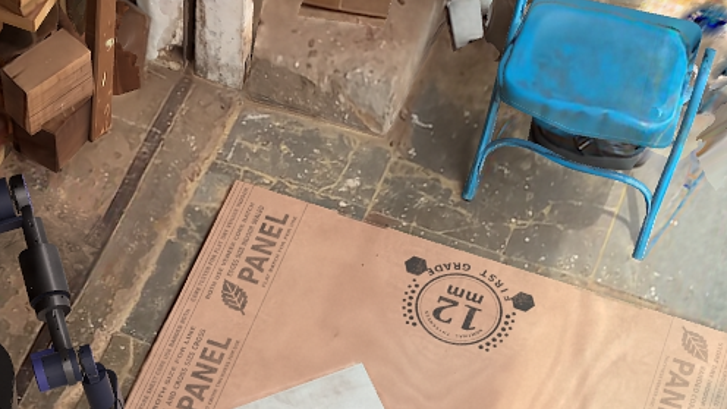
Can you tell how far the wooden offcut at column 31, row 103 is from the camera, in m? 5.04 m.
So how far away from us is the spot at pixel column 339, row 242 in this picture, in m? 5.19 m.
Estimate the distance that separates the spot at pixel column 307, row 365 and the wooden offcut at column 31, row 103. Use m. 0.82 m.
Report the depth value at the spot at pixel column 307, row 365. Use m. 4.98 m.
